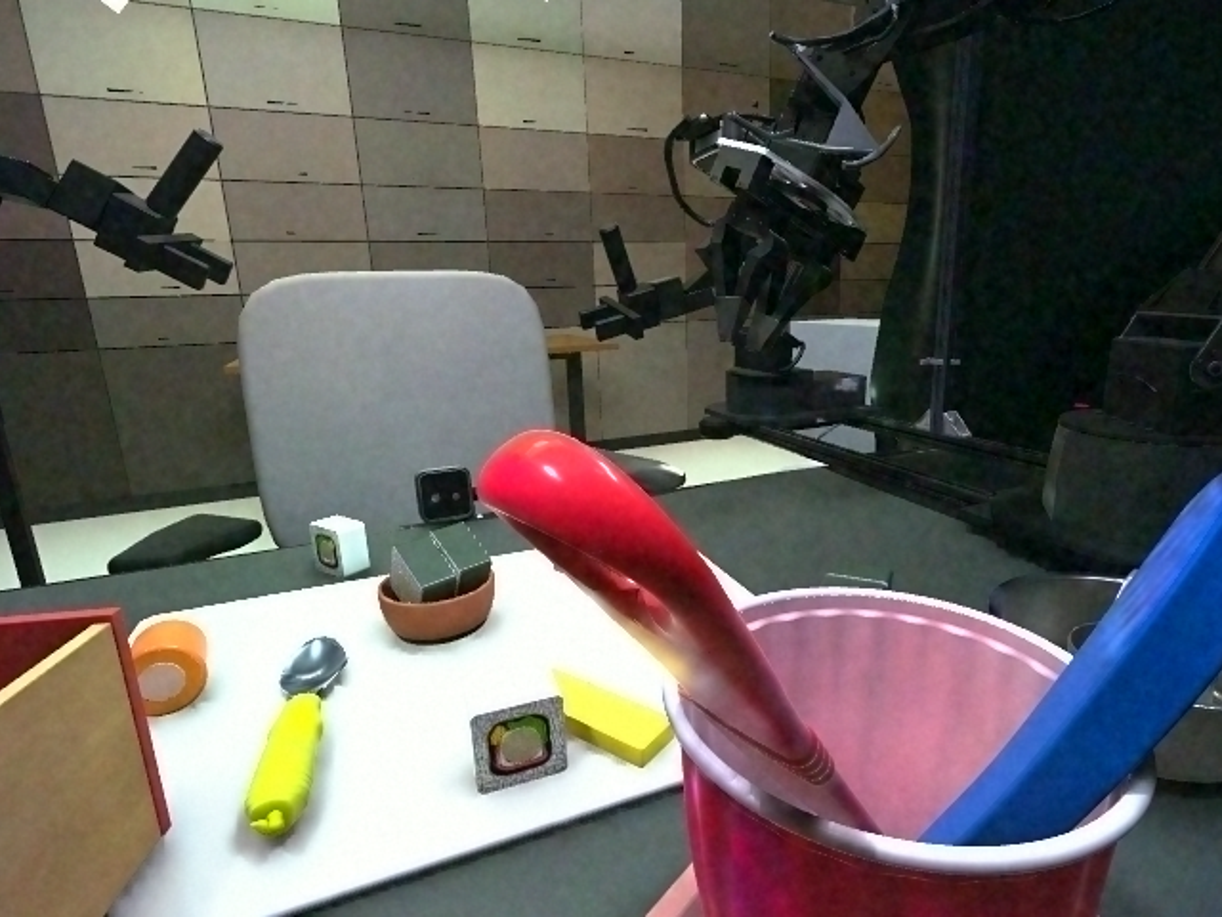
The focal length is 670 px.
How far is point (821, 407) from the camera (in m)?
0.959
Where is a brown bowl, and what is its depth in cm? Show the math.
Position in the image: (434, 616)
Endpoints: (381, 612), (492, 604)
Apparent span = sqrt((492 - 381)^2 + (612 - 604)^2) = 111 px
Physical span ≈ 6.0 cm
Distance from the camera = focal length * physical span / apparent span = 670 * 6.0 / 111 = 36.2 cm
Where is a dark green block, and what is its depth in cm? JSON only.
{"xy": [472, 577], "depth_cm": 39.0}
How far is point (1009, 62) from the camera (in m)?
0.704
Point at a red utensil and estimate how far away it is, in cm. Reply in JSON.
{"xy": [680, 591], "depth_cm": 5.3}
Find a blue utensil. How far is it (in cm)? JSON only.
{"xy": [1028, 795], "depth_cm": 12.4}
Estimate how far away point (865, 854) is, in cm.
10.6
